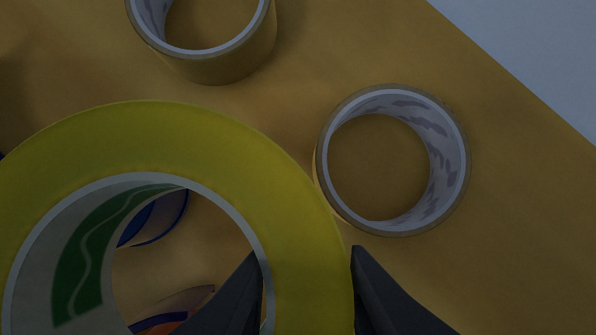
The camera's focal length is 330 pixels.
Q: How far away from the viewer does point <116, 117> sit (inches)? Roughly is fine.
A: 4
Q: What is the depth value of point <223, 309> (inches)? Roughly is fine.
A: 3
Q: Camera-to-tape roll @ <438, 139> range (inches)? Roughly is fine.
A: 8
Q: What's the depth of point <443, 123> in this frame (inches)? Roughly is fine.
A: 8
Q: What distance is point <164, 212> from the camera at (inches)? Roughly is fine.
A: 8
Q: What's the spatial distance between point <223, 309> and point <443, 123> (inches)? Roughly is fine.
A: 7
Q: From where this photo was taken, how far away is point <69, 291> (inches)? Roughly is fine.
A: 5
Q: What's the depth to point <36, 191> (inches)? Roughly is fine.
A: 4
